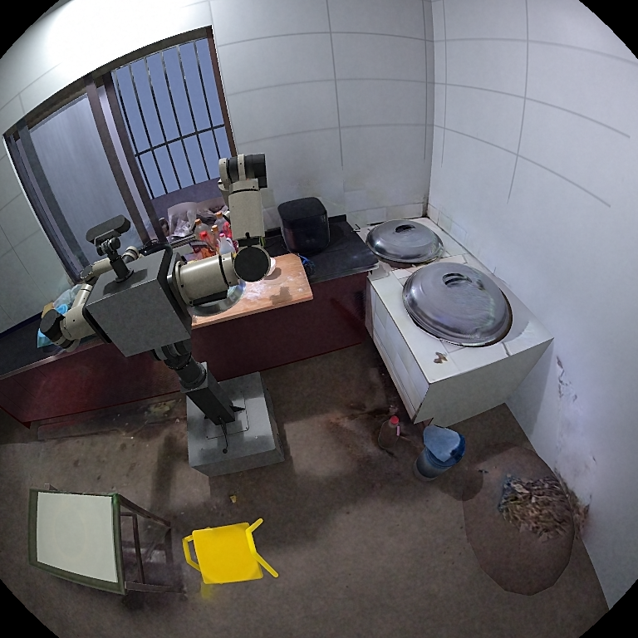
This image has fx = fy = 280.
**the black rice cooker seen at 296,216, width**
0.27 meters

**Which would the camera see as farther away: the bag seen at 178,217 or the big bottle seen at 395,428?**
the bag

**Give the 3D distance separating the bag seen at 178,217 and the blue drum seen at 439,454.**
2.05 meters

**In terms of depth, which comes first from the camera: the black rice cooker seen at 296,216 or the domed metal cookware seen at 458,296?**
the domed metal cookware

